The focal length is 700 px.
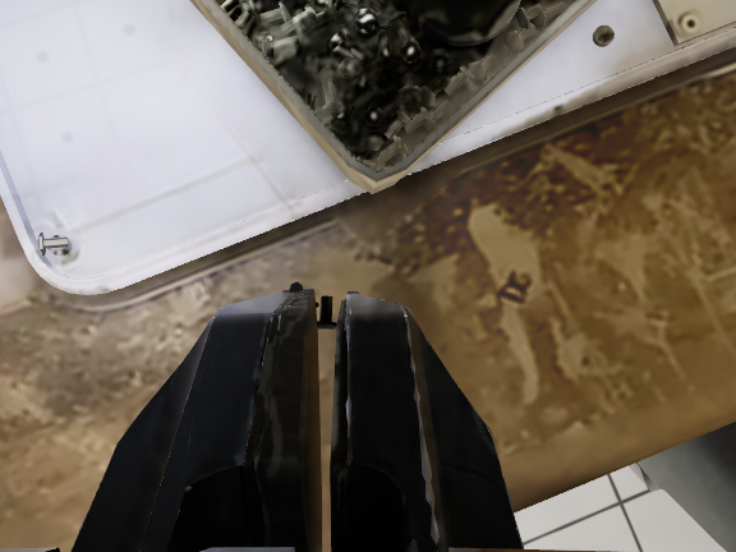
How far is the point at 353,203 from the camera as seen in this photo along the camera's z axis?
0.154 meters

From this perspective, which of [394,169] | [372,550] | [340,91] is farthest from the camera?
[340,91]

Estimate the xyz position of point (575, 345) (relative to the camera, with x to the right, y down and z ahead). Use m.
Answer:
(0.045, 0.015, 0.154)

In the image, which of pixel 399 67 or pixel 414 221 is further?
pixel 414 221

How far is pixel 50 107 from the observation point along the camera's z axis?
0.475 feet

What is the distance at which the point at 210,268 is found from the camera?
152 mm

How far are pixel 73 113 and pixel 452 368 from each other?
97mm

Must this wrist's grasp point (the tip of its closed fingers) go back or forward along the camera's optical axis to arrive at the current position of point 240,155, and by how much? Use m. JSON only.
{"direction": "forward", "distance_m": 0.036}

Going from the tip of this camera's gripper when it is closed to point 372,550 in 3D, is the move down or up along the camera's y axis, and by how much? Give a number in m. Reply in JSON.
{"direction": "down", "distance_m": 0.018}

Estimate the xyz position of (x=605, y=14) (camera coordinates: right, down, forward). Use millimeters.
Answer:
(50, -55, 149)

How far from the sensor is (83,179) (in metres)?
0.144

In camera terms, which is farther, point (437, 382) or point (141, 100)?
point (141, 100)

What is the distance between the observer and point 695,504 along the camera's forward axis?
0.291 meters

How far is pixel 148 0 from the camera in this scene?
0.146m

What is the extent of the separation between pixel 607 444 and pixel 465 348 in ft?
0.122

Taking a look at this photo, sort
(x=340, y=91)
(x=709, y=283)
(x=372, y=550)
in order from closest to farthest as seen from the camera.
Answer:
(x=372, y=550)
(x=340, y=91)
(x=709, y=283)

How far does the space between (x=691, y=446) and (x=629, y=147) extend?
0.590 ft

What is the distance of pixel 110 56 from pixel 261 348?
0.333 feet

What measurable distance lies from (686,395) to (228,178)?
0.360 ft

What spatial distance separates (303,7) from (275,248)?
0.164 feet

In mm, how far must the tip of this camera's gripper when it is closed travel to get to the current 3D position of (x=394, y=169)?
25

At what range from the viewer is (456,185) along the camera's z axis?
154 mm

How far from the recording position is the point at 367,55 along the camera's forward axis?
132mm

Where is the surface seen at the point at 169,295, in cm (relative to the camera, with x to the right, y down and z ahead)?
(-4.3, 0.4, 15.2)

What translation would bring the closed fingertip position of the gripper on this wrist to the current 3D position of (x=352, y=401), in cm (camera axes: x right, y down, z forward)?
(0.5, 0.7, -4.6)

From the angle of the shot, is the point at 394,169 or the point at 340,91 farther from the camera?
the point at 340,91

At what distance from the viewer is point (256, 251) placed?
15.3 cm
